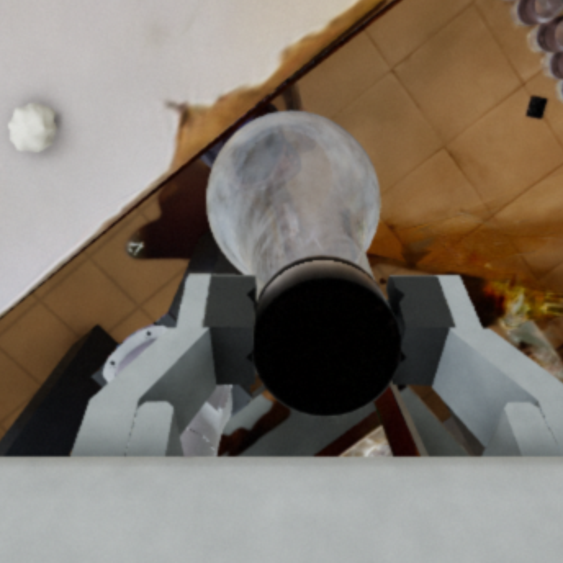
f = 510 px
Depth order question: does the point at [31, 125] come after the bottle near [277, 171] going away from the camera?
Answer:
yep
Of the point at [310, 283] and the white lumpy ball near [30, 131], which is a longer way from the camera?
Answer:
the white lumpy ball near [30, 131]
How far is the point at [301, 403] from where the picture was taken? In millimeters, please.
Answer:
104 millimeters
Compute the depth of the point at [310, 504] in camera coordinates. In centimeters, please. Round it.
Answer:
6 centimeters
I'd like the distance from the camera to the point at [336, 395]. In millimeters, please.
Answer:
103 millimeters
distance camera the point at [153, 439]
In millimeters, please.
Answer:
78 millimeters
